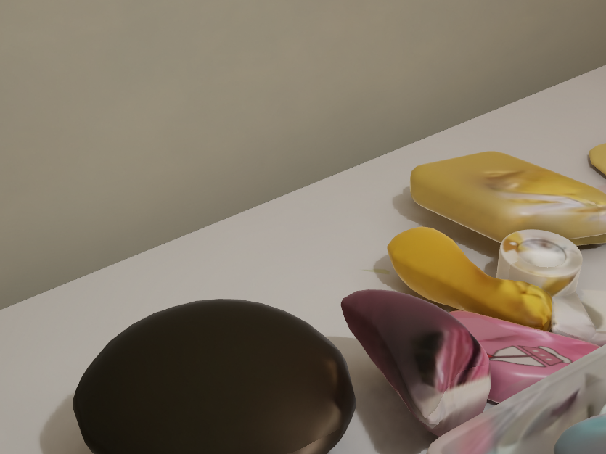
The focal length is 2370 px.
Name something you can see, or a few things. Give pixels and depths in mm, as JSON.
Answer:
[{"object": "dark brown ovoid", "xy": [235, 426], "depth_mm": 1937}, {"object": "dark pink wedge", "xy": [437, 344], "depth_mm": 2011}]

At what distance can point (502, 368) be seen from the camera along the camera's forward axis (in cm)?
209.6

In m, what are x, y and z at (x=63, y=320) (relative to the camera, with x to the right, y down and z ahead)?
(-0.236, 0.093, 2.332)

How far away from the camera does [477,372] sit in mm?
2054

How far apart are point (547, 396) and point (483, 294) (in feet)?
0.861

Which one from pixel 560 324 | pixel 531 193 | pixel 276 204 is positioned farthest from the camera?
pixel 276 204

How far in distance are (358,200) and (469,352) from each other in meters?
0.493

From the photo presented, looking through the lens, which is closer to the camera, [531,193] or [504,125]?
[531,193]

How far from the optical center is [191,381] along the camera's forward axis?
1954 millimetres

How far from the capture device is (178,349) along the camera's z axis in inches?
78.02

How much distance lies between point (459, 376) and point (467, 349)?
2.5cm

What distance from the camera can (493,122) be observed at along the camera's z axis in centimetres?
264.8

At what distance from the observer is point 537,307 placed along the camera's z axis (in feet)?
7.232

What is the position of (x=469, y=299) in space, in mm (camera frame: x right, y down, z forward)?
(157, 68, 2233)

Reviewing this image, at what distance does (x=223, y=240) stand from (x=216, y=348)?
485mm

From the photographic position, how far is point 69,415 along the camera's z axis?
7.123ft

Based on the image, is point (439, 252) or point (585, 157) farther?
point (585, 157)

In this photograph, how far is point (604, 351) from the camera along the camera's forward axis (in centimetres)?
201.6
